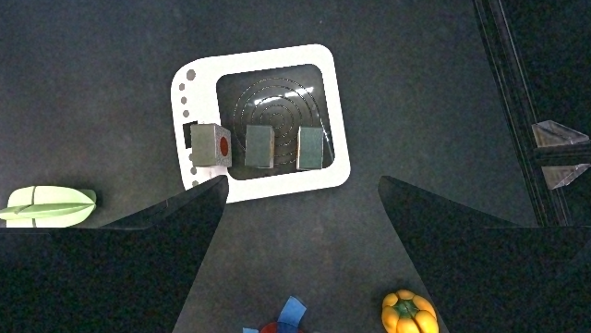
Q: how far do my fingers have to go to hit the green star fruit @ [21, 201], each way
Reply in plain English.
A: You'd move 28.1 centimetres to the left, 5.9 centimetres down and 7.1 centimetres forward.
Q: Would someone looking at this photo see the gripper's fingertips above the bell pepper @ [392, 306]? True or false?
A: True.
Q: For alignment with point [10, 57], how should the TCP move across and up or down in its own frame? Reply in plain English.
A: The in-plane displacement from the gripper axis to point [10, 57] amounts to 34.2 centimetres to the left and 7.4 centimetres up.
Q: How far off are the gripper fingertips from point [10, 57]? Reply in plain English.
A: I'd put it at 39.1 centimetres.
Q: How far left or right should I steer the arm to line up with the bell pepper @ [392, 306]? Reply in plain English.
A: It comes to 10.2 centimetres to the right.
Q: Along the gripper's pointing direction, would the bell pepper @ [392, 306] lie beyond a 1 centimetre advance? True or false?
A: True.
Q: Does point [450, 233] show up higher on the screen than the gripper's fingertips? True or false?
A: False.
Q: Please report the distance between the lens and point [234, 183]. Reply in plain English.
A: Approximately 20.0 centimetres.
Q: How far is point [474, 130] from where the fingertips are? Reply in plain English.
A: That's about 26.2 centimetres.
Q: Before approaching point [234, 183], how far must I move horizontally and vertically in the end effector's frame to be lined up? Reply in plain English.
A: The in-plane displacement from the gripper axis to point [234, 183] amounts to 6.7 centimetres to the left and 4.5 centimetres down.
